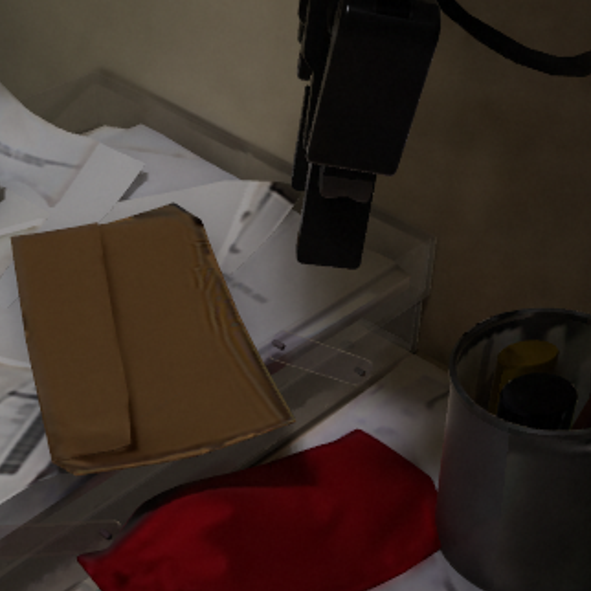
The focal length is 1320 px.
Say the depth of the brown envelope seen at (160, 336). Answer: 60cm
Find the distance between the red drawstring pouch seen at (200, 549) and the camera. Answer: 52cm
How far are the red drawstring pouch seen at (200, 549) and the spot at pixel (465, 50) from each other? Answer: 26cm
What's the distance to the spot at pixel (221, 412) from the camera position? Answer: 54cm
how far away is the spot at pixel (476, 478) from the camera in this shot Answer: 53cm
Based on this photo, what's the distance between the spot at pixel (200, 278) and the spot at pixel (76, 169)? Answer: 15cm
